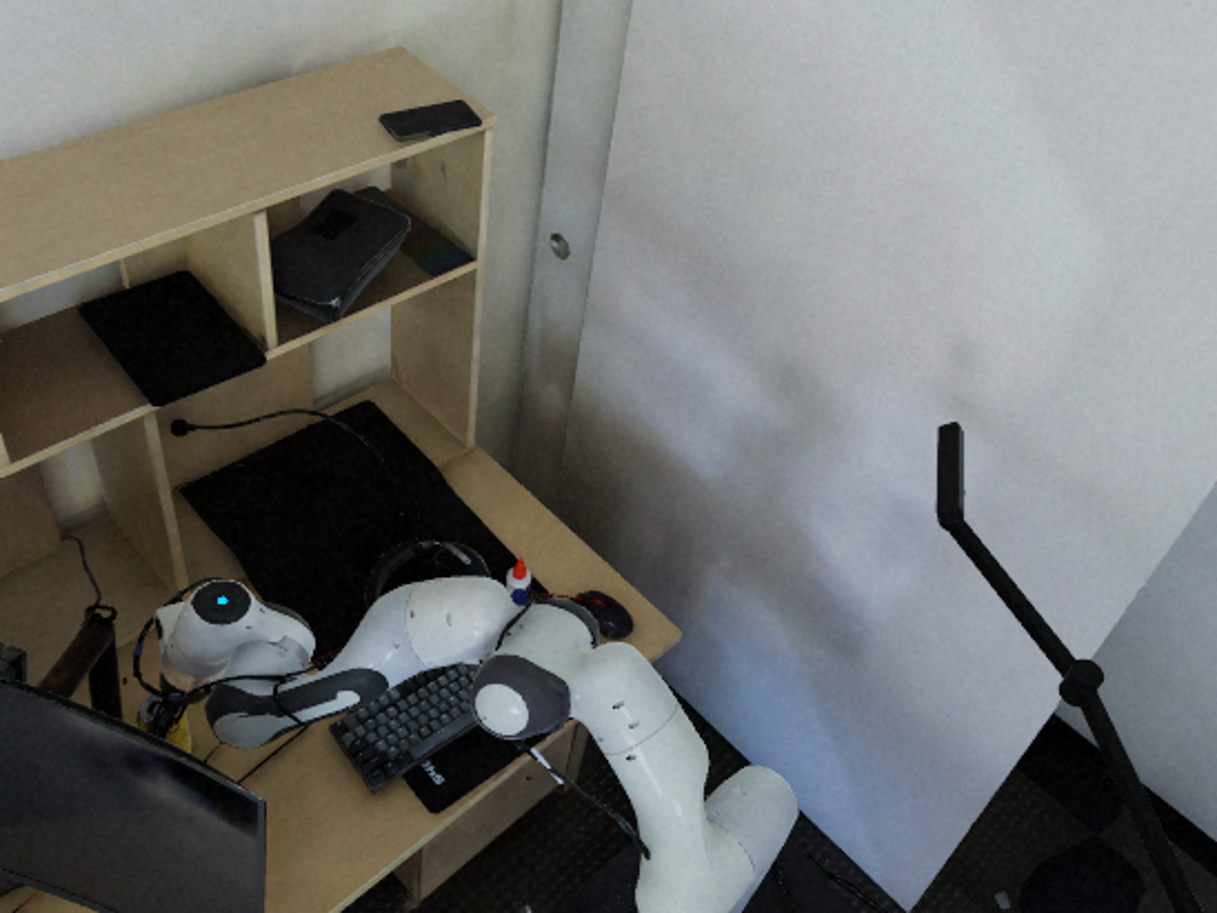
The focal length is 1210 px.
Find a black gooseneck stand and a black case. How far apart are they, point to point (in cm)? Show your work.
Black gooseneck stand: at (385, 532), depth ≈ 220.5 cm
Black case: at (338, 241), depth ≈ 186.7 cm
Difference in the image plane ≈ 49.1 cm
Depth difference = 220.5 − 186.7 = 33.8 cm
Total distance = √(difference in the image plane² + depth difference²) = √(49.1² + 33.8²) = 59.6 cm
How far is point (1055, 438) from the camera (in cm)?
185.0
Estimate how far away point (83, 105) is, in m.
1.69
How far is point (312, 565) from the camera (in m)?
2.15
